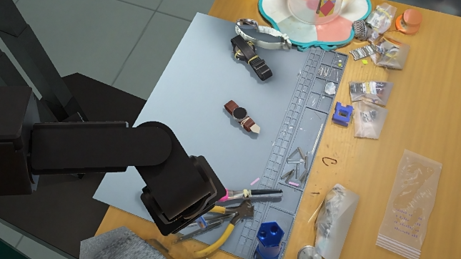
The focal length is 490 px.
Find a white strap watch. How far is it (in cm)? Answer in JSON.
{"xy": [240, 22], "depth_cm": 98.4}
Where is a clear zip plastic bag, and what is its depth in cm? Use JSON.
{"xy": [409, 198], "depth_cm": 79.8}
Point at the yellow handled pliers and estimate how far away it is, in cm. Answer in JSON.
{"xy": [245, 209], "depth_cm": 80.4}
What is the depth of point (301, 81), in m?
0.946
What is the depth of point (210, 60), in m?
0.981
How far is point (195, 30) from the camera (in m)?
1.025
